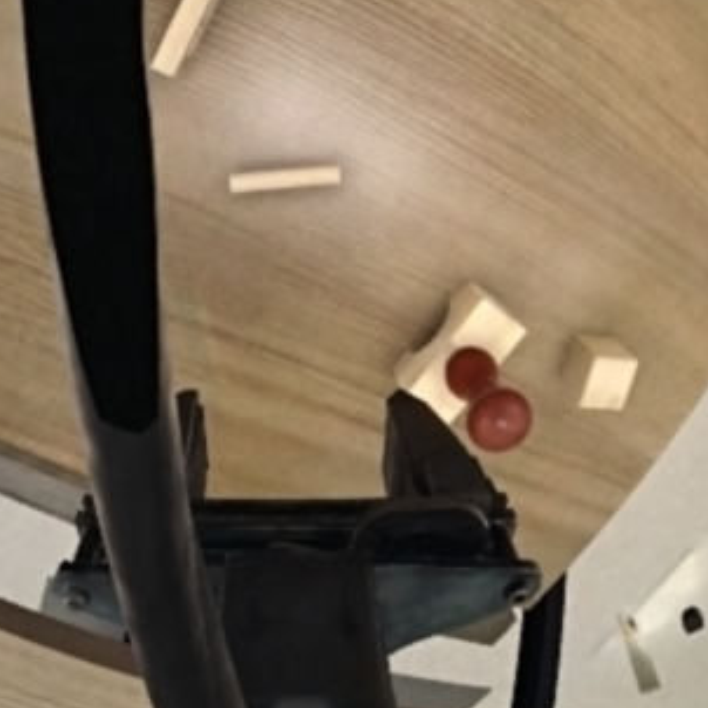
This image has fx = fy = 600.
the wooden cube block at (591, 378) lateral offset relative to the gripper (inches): right by 6
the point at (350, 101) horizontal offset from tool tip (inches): right by 1
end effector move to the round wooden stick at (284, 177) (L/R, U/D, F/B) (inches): left by 0, up by 2, forward by 5
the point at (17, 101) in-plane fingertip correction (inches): left by 5, up by 3
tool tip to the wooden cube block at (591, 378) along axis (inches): 4
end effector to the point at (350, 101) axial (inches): 5
